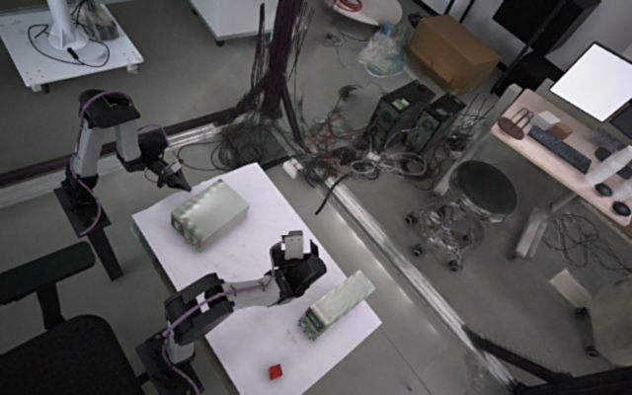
[request] Not the length, the width: how wide is the grey-green box near (193, 218)?
[reply] 0.24m or so.
[request] Who's farther from the camera here, the grey-green box near (193, 218) or the computer near (393, 116)?
[reply] That's the computer.
[request] Find the real distance, not the image one, between the stool near (473, 189) and the grey-green box near (193, 218).
[reply] Close to 1.31m.
